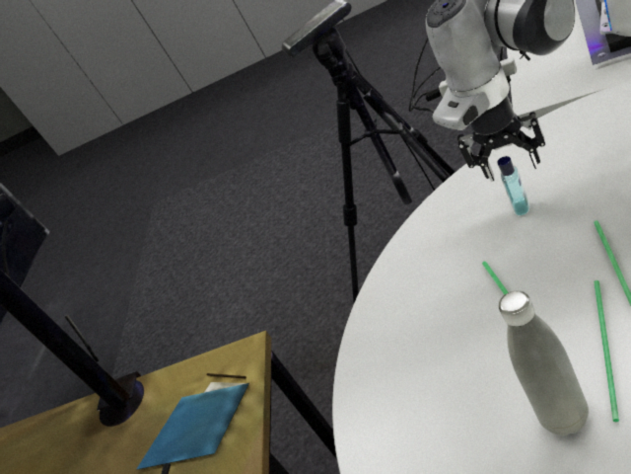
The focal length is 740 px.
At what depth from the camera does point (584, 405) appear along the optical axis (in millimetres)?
987

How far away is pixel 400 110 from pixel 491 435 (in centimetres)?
235.0

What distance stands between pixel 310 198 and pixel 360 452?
2.00 m

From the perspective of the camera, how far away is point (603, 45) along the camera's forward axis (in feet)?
5.24

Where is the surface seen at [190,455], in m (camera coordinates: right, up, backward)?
(-0.217, -0.380, -1.294)

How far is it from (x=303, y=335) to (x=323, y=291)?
191 millimetres

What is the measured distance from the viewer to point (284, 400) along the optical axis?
7.648ft

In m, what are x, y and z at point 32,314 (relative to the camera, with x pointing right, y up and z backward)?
(-0.499, -0.136, -1.309)

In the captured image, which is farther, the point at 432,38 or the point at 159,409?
the point at 159,409

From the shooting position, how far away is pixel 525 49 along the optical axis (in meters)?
1.12

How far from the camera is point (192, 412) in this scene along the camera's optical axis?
4.495 ft

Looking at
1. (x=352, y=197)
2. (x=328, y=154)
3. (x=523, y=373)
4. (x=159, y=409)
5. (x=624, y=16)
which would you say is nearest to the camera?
(x=523, y=373)

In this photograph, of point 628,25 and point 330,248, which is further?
point 330,248

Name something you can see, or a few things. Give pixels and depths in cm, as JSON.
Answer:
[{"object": "metal bottle", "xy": [550, 367], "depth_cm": 91.5}, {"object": "blue sanitizer bottle", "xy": [519, 200], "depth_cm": 133.1}, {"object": "green straw", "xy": [620, 278], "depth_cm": 114.6}]

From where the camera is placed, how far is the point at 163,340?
9.322 feet

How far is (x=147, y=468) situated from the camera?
4.353 feet

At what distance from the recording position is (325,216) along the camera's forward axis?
293.7 cm

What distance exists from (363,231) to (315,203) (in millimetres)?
343
